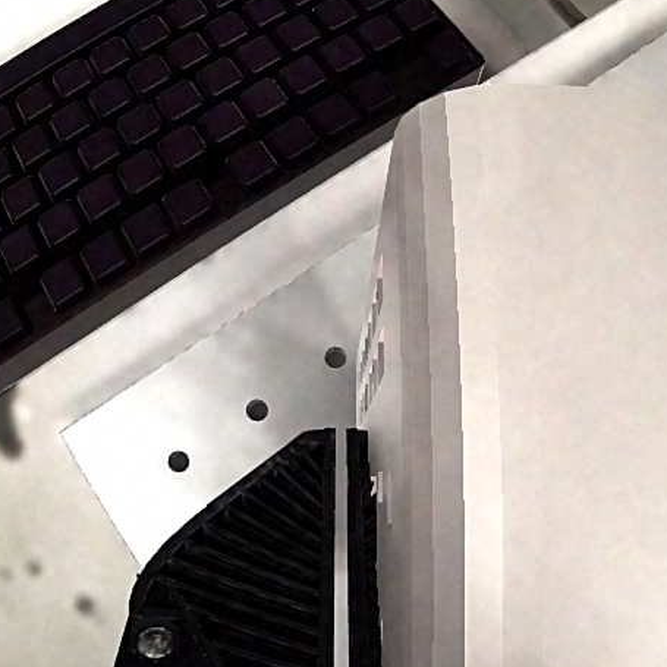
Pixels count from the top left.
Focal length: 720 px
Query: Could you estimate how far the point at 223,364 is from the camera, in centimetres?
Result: 19.1 centimetres
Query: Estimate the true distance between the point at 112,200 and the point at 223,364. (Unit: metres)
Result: 0.110 metres
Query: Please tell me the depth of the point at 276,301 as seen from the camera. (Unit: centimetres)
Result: 19.4 centimetres
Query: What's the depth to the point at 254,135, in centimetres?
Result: 27.6 centimetres
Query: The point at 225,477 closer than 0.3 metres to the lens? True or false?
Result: true
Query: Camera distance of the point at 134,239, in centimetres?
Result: 26.1 centimetres
